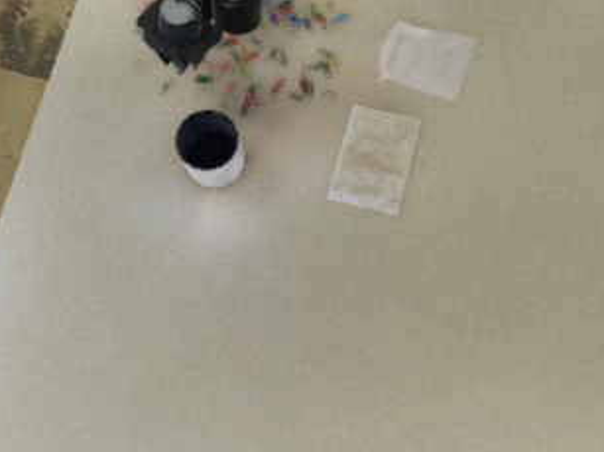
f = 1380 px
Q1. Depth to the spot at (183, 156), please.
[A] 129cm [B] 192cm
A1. B

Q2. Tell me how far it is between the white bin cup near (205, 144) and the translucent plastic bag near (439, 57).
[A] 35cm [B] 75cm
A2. A

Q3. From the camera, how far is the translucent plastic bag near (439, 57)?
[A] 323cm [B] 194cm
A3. B

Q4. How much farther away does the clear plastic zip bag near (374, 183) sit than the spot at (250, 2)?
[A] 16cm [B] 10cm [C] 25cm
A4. C

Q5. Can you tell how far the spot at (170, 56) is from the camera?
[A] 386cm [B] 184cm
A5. B

